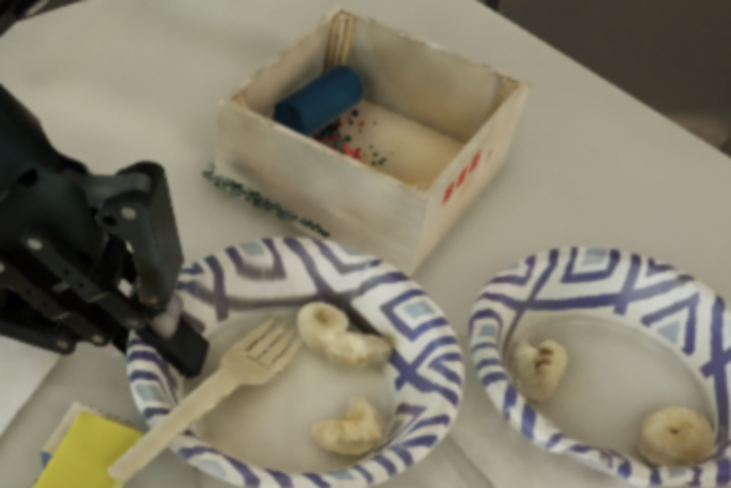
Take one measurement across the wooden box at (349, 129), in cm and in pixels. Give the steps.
Real span ≈ 15.8 cm
Endpoints: (238, 85), (486, 185)
Span in the image = √((486 − 238)² + (185 − 85)²) = 267 px
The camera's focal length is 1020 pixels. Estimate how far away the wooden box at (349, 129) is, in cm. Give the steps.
Distance from the camera = focal length × real span ÷ span in the image = 1020 × 15.8 ÷ 267 = 60.4 cm
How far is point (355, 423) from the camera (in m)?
0.454
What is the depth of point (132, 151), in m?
0.629
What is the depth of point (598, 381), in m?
0.522
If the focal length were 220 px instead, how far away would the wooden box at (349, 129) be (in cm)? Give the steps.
Distance from the camera = focal length × real span ÷ span in the image = 220 × 15.8 ÷ 267 = 13.0 cm
